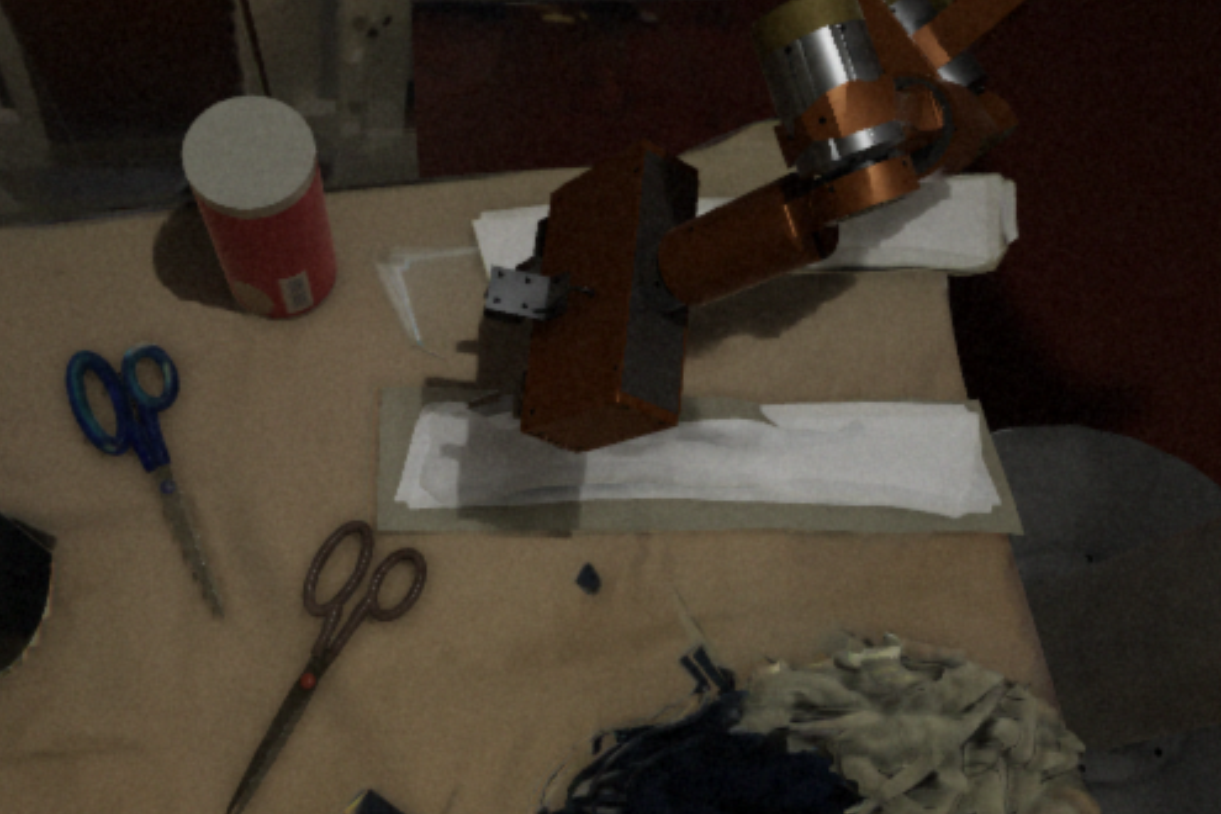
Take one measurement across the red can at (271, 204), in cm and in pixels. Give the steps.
True span ≈ 8.0 cm
Opposite edges: (207, 229), (322, 186)
Apparent span = sqrt((322 - 207)^2 + (229 - 186)^2) = 123 px
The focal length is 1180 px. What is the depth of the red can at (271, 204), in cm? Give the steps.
Depth = focal length * true span / apparent span = 1180 * 8.0 / 123 = 76.7 cm
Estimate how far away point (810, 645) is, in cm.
79.4
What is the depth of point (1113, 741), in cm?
117.8
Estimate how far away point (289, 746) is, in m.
0.752
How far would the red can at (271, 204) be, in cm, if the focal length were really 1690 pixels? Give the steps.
Depth = focal length * true span / apparent span = 1690 * 8.0 / 123 = 109.9 cm
